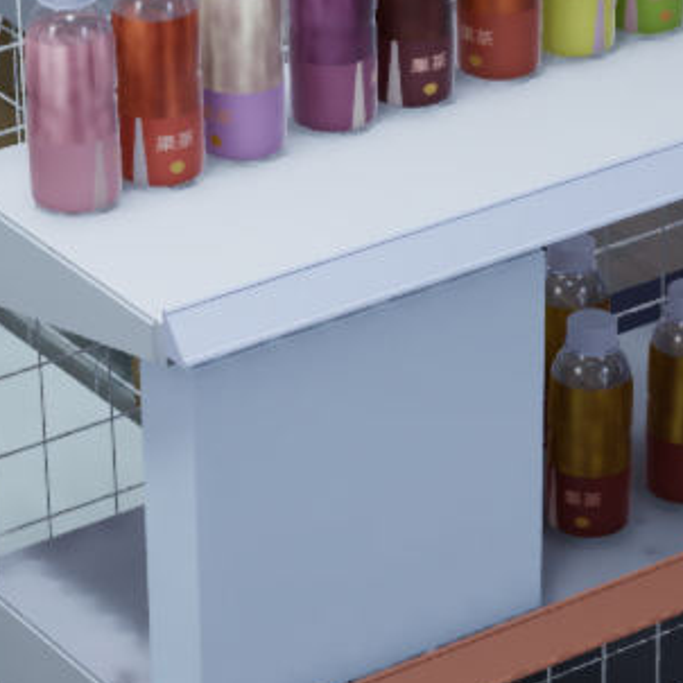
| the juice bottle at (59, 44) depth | 2.76 metres |
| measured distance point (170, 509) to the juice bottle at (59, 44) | 0.33 metres |
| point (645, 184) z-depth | 2.88 metres |
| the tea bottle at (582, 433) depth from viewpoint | 3.02 metres |
